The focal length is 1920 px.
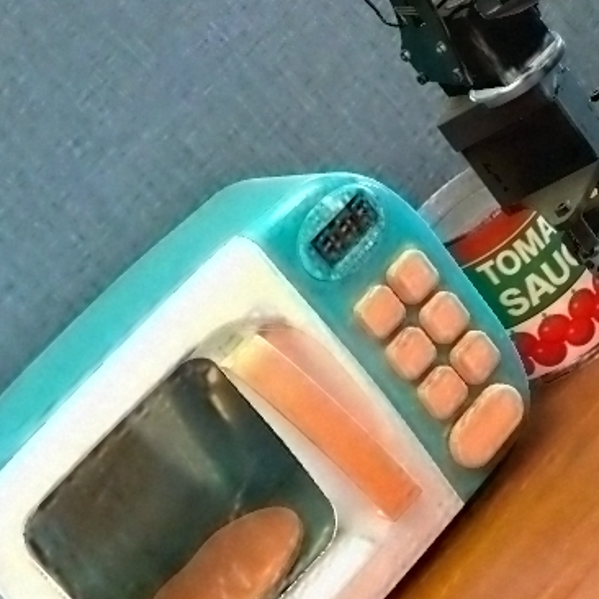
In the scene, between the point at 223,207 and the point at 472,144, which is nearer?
the point at 472,144

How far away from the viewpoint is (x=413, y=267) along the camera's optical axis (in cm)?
75.8

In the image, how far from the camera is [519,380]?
0.790 metres

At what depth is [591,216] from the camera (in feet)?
2.316

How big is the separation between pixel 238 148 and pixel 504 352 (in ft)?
0.507

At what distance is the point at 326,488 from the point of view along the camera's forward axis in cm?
75.6

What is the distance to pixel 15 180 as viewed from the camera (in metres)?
0.801

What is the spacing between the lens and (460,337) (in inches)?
30.53

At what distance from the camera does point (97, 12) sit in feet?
2.670

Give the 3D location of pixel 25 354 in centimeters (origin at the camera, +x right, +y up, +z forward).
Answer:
(-11.4, -2.3, 80.6)

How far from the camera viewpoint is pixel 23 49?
800mm

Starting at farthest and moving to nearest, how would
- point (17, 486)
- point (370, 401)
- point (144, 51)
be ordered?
1. point (144, 51)
2. point (370, 401)
3. point (17, 486)

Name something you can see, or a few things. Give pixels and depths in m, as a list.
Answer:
- teal toy microwave (259, 478): 0.746 m

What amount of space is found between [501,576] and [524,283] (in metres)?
0.142

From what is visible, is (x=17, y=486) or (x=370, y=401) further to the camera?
(x=370, y=401)

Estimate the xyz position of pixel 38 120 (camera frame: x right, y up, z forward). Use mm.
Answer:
(-109, 75, 804)

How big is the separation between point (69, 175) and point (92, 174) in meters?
0.010

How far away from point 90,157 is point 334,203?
4.97 inches
